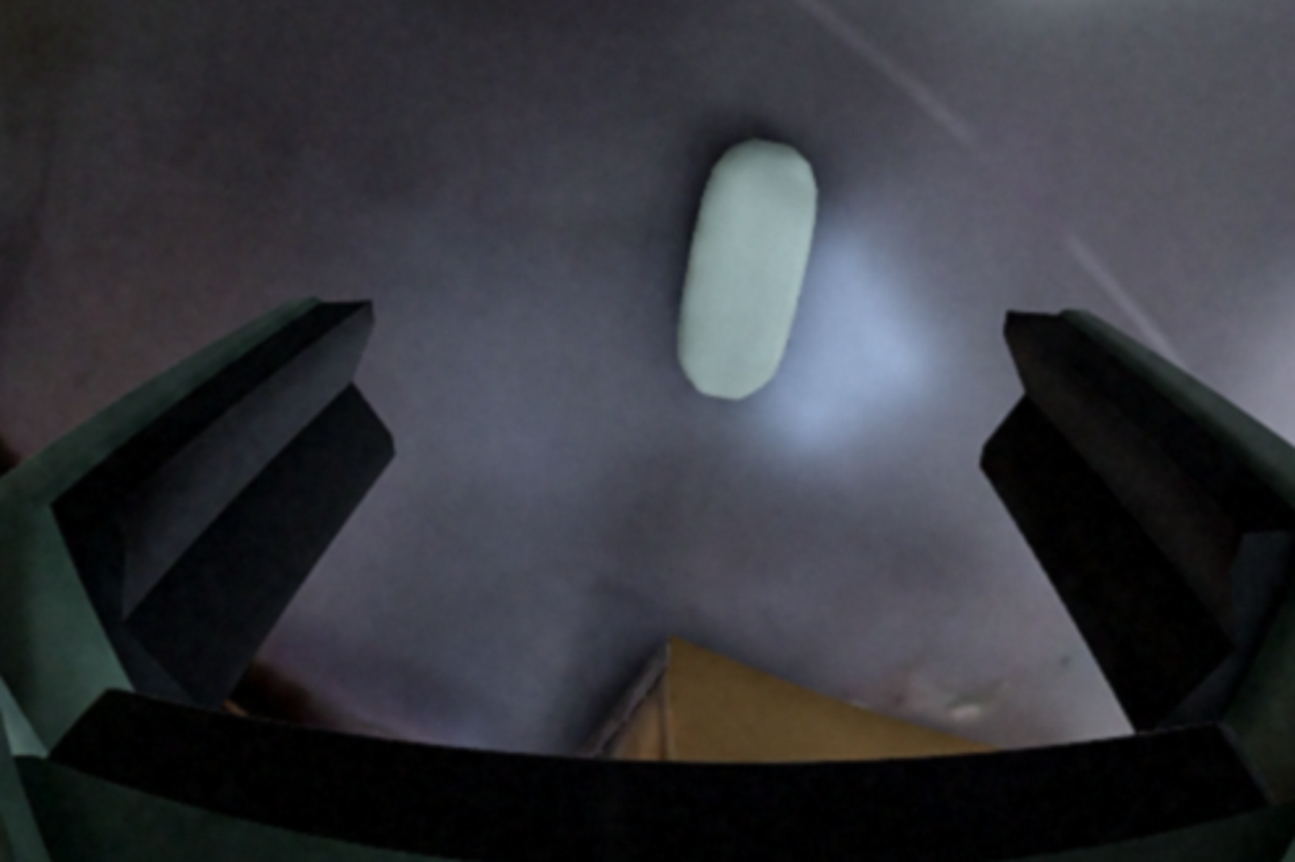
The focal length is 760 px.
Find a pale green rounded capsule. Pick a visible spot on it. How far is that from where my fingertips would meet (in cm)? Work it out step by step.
Where the fingertips would meet: at (688, 343), depth ≈ 10.3 cm
Pale green rounded capsule: at (751, 295), depth ≈ 15.8 cm
Ahead = object depth − fingertip depth = 15.8 − 10.3 = 5.5 cm
Right of the fingertips ≈ 1.2 cm
Down from the fingertips ≈ -1.8 cm
Straight-line distance = √(ahead² + right² + down²) = √(5.5² + 1.2² + (-1.8)²) = 5.9 cm
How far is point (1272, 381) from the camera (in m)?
0.18
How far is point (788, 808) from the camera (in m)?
0.02
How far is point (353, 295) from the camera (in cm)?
16.7
